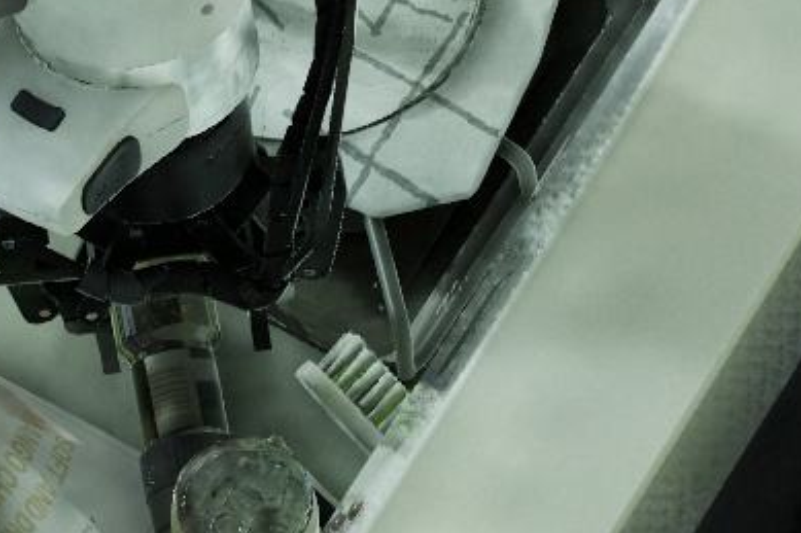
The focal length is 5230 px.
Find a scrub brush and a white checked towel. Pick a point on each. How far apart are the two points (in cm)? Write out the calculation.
Scrub brush: at (369, 404), depth ≈ 211.0 cm
White checked towel: at (410, 165), depth ≈ 213.7 cm
Difference in the image plane ≈ 9.8 cm
Depth difference = 213.7 − 211.0 = 2.7 cm
Straight-line distance = √(difference in the image plane² + depth difference²) = √(9.8² + 2.7²) = 10.2 cm
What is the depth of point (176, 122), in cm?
190.7
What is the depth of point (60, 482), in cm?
210.2
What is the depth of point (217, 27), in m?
1.890
